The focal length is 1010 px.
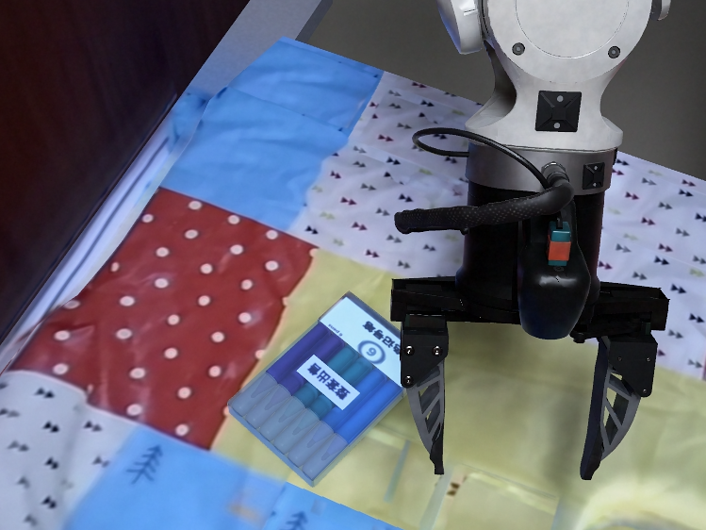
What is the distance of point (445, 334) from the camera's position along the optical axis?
53.5 centimetres

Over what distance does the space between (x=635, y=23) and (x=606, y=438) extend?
0.229m

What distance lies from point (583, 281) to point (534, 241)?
0.033 m

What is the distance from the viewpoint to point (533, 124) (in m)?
0.480

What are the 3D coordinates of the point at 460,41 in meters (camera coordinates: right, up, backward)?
(0.052, 0.109, -0.491)

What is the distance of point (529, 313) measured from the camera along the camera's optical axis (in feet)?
1.543

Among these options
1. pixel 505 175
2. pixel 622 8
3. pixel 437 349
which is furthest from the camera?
pixel 437 349

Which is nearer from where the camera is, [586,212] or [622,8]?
[622,8]

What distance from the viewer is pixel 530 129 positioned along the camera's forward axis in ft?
1.578

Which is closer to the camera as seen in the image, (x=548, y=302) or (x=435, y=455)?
(x=548, y=302)

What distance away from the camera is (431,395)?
0.560 m

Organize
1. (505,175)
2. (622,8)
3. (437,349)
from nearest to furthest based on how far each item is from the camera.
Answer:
(622,8) → (505,175) → (437,349)

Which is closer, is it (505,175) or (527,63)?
(527,63)

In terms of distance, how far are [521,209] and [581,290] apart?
0.172ft

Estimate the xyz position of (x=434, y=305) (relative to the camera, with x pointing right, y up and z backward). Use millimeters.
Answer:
(43, -21, -531)

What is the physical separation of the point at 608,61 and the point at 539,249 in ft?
0.300

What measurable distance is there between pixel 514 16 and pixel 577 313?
0.139 meters

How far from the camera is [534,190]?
0.491m

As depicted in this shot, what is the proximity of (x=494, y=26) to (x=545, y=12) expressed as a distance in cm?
2.3

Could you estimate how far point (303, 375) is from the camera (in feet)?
2.595

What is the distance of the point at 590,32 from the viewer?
45.5 centimetres

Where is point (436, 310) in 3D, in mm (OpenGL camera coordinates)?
(45, -25, -541)

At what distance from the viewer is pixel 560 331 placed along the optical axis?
1.556ft
